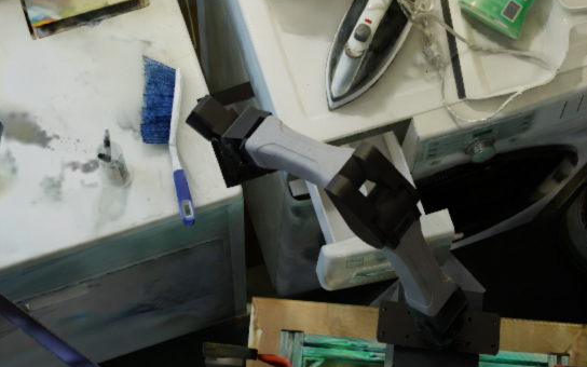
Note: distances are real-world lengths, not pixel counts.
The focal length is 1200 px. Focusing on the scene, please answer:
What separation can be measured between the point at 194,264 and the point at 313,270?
0.400 meters

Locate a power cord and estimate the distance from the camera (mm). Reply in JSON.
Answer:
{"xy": [434, 53], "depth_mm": 2097}

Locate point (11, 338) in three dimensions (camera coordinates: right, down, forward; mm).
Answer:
(-578, 317, 2455)

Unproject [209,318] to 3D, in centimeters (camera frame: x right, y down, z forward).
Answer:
(-20.1, 32.5, 287.9)

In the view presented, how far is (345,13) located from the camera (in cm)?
211.7

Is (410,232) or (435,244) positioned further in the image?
(435,244)

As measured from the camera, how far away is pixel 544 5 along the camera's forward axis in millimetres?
2138

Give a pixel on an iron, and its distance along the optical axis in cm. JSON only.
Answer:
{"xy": [373, 4], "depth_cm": 199.6}

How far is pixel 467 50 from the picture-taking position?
2.110m

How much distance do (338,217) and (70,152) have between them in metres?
0.490

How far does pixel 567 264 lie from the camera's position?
307.3cm

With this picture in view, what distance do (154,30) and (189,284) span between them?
1.957 feet

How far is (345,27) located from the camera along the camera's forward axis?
2064mm

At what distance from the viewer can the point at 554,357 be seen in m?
2.087

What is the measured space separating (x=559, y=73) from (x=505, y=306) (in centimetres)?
104.9

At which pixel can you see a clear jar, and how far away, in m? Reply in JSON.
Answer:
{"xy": [110, 171], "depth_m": 2.037}

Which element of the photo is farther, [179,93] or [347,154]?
[179,93]

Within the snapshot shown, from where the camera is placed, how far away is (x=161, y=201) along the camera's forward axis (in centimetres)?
209.4

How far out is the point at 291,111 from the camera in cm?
206.9
